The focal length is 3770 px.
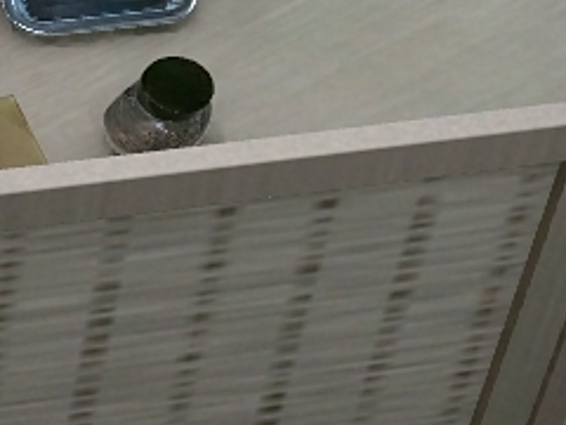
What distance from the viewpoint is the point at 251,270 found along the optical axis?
2.34m

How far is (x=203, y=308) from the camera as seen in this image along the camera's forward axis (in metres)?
2.36

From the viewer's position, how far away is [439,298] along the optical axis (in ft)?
7.95

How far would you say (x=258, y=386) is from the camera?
8.036ft

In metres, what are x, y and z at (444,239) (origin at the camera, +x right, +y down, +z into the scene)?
(0.101, 0.017, 2.370)

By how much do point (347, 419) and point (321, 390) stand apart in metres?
0.05

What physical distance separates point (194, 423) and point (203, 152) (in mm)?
295

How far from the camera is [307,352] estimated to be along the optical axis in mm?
2433

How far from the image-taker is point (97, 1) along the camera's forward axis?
11.901 ft

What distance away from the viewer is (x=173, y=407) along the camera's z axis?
244.2 cm

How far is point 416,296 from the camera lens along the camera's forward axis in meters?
2.41

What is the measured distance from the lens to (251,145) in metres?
2.24

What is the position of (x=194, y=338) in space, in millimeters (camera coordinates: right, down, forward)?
(-56, 80, 2385)

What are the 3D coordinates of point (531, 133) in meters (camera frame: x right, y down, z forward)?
(0.150, -0.048, 2.280)
